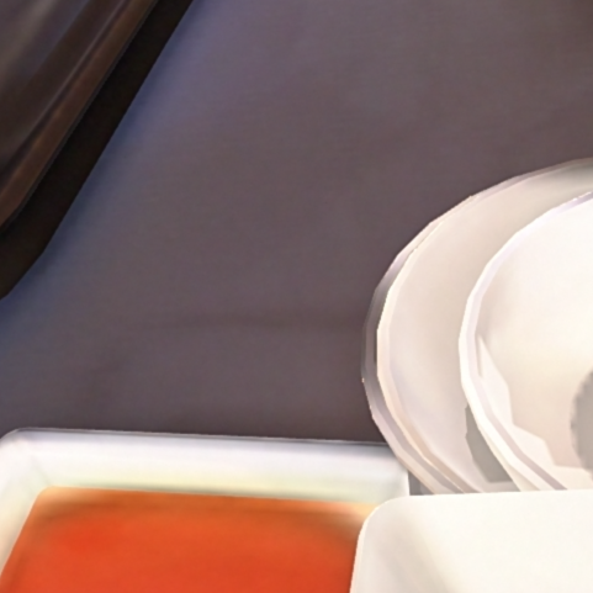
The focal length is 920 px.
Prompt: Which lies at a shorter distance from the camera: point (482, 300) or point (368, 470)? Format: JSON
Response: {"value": "point (482, 300)"}

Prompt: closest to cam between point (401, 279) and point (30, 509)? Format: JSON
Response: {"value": "point (401, 279)"}

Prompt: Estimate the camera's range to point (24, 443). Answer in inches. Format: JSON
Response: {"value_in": 6.6}

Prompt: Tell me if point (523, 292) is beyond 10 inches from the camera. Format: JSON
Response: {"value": false}

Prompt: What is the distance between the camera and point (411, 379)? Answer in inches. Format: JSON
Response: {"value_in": 5.1}

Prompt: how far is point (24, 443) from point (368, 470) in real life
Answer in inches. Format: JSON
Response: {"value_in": 2.5}

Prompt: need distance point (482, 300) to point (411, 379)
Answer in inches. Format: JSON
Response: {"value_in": 0.6}

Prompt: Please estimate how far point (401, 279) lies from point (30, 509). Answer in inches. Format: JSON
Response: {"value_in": 3.2}

